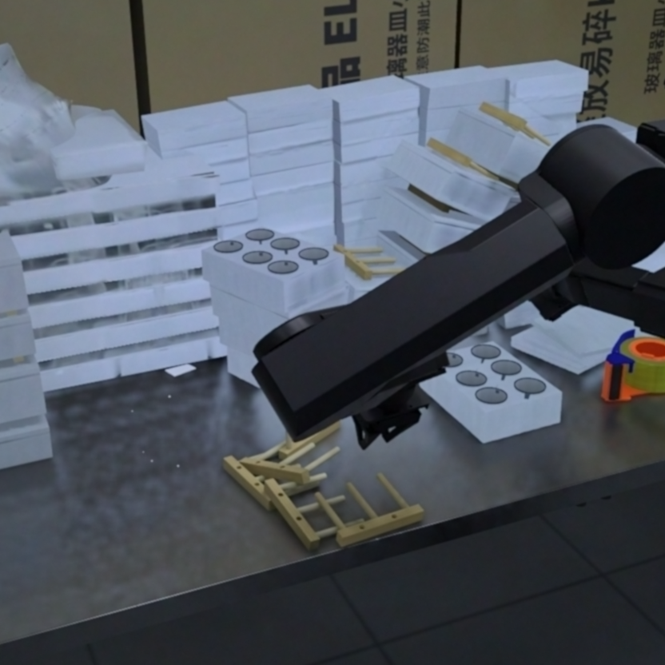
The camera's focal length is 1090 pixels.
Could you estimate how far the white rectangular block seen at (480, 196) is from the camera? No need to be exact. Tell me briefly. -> About 2.0 m from the camera.
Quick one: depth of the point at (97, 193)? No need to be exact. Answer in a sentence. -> It's about 1.8 m away.
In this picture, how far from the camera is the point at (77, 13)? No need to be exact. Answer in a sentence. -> It's about 1.9 m away.
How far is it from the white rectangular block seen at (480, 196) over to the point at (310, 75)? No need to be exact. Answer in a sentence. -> I get 0.5 m.
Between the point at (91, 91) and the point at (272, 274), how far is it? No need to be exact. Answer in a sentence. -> They're about 0.6 m apart.
